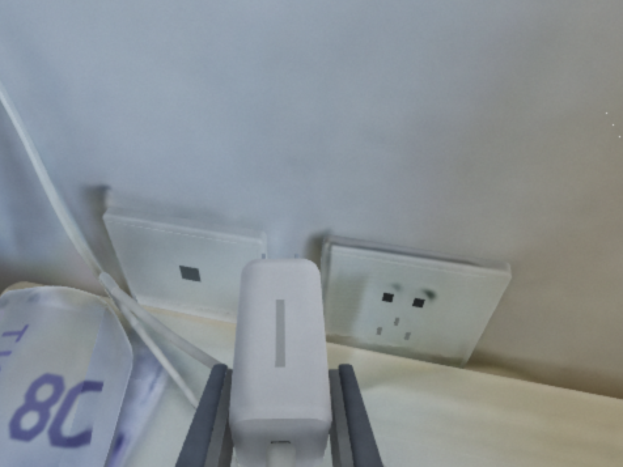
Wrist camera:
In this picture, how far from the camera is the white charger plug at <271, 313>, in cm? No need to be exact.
13
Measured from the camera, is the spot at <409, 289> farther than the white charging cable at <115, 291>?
yes
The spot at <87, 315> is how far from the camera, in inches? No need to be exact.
8
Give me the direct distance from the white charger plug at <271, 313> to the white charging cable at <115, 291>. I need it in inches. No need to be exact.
3
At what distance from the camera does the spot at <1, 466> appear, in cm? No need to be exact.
16
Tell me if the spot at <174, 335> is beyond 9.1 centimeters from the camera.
yes
